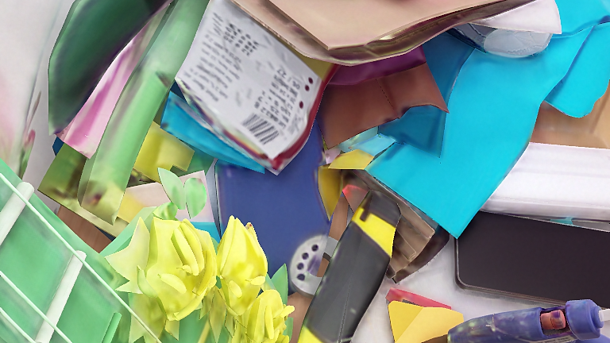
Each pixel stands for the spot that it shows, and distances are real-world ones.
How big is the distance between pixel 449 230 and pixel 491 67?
0.566 ft

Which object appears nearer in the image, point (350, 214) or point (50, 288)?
point (50, 288)

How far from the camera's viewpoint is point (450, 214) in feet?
1.815

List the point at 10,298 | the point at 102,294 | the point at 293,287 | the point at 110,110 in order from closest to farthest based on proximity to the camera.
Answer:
the point at 10,298
the point at 102,294
the point at 110,110
the point at 293,287

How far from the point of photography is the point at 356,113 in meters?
0.575

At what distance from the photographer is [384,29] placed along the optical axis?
49.5cm

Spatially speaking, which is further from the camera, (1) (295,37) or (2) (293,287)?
(2) (293,287)

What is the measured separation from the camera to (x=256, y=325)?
42.2 centimetres

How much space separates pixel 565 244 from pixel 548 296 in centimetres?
5.5

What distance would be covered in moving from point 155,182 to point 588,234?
36.5 cm

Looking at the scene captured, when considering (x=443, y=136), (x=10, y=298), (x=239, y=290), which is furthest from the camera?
(x=443, y=136)

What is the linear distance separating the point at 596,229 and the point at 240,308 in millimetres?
348

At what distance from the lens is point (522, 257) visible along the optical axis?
56.1 cm

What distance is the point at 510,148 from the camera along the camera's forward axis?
22.92 inches

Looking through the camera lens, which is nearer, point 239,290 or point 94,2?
point 239,290

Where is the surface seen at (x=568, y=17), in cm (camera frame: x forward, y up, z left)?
(69.7, 15.9, -27.0)

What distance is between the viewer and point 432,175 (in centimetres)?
55.8

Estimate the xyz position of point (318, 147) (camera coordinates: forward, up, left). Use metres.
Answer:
(0.568, 0.020, -0.011)

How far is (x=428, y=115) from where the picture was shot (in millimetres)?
582

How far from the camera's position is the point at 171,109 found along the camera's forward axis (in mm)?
503

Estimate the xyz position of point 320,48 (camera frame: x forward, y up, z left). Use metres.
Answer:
(0.484, 0.087, -0.011)

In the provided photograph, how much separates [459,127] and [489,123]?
30 mm

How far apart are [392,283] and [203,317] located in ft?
0.683
